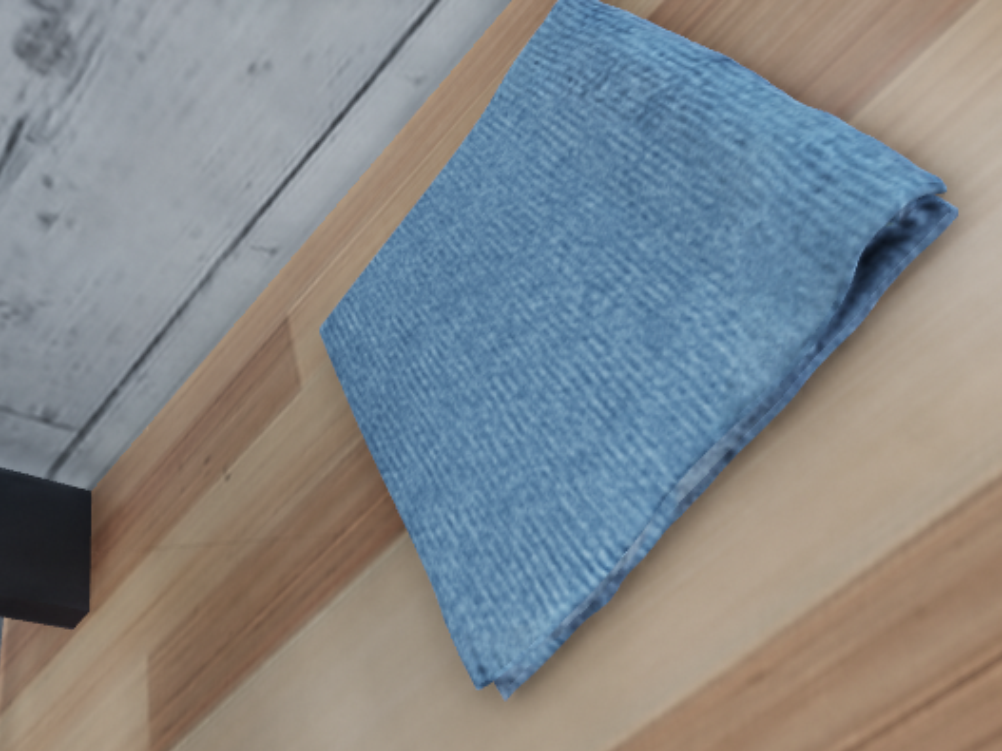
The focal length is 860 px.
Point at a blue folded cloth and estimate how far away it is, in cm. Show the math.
Location: (523, 314)
Endpoints: (396, 507), (776, 87)
Span in pixels = sqrt((776 - 396)**2 + (507 - 87)**2) = 566 px
Actual span ~ 10.0 cm
Distance from the camera = focal length * actual span / span in pixels = 860 * 10.0 / 566 = 15.2 cm
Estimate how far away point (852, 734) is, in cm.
10.2
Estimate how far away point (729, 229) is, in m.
0.13
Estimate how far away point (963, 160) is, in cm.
11.8
